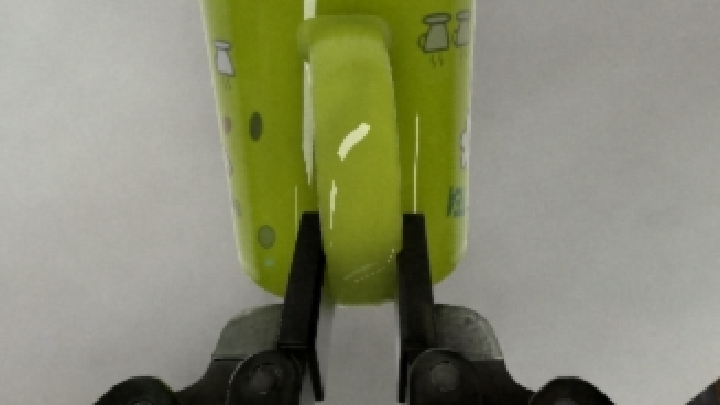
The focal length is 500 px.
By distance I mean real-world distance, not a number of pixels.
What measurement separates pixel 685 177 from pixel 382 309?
0.582ft

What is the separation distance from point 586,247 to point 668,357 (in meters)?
0.113

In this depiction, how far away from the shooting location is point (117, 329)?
10.95 inches

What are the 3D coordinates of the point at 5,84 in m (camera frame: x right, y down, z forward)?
(-0.147, -0.050, 0.217)

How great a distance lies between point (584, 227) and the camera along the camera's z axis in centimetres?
26.5

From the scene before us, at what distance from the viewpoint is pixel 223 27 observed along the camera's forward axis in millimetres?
132

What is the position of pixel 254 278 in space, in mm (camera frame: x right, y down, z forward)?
(-34, 25, 167)

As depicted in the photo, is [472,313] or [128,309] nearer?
[472,313]

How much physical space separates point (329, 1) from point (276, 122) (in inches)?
1.34

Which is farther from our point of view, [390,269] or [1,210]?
[1,210]

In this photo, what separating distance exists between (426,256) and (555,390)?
3.7 centimetres

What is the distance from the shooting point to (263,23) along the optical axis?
0.124 meters

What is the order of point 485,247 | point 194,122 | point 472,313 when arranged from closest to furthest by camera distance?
point 472,313 < point 194,122 < point 485,247

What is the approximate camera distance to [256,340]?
0.095 meters

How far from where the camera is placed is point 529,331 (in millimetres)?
296

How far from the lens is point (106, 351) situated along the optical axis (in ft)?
0.934

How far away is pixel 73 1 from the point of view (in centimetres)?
20.4
